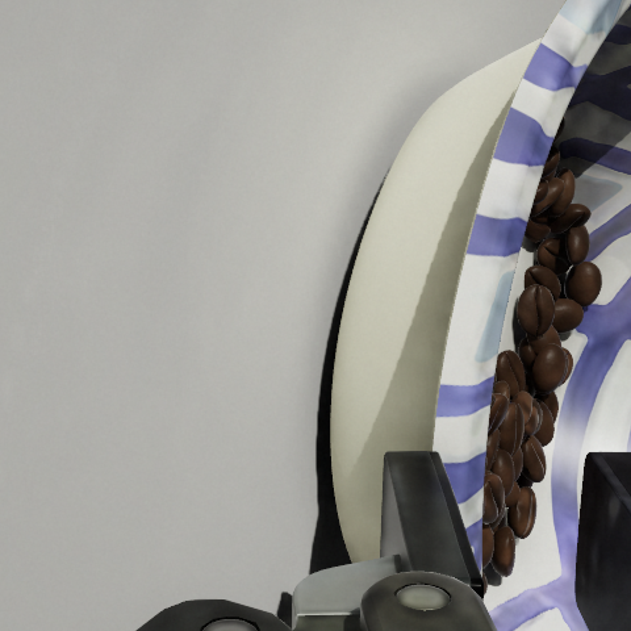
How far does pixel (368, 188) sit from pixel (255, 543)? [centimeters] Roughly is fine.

I'd say 6 centimeters.

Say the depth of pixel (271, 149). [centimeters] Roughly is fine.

Roughly 18 centimeters from the viewpoint.

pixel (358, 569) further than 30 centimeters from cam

No.

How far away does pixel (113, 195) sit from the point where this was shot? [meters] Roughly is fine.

0.16 meters from the camera.

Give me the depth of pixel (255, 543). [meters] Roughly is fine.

Estimated at 0.20 meters.

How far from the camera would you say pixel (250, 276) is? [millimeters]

I'd say 185 millimeters.

